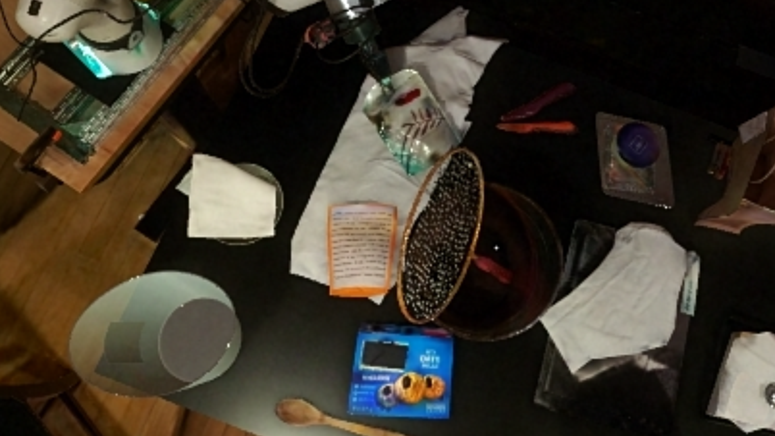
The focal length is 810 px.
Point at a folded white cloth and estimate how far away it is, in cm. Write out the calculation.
Position in the image: (596, 321)
Endpoints: (569, 369), (680, 245)
Size in pixels = √((680 − 569)² + (369 − 245)²) = 166 px
True size ≈ 33.9 cm
Depth = focal length × true size / size in pixels = 810 × 33.9 / 166 = 165.4 cm
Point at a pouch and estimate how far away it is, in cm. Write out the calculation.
Position in the image: (409, 124)
Endpoints: (382, 140), (437, 101)
Size in pixels = √((437 − 382)² + (140 − 101)²) = 67 px
True size ≈ 14.3 cm
Depth = focal length × true size / size in pixels = 810 × 14.3 / 67 = 172.9 cm
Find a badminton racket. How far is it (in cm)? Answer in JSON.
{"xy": [477, 257], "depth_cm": 149.0}
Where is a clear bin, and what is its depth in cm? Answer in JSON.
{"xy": [133, 330], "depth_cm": 145.8}
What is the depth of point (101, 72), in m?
1.679
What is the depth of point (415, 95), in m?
1.688
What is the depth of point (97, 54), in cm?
161.3
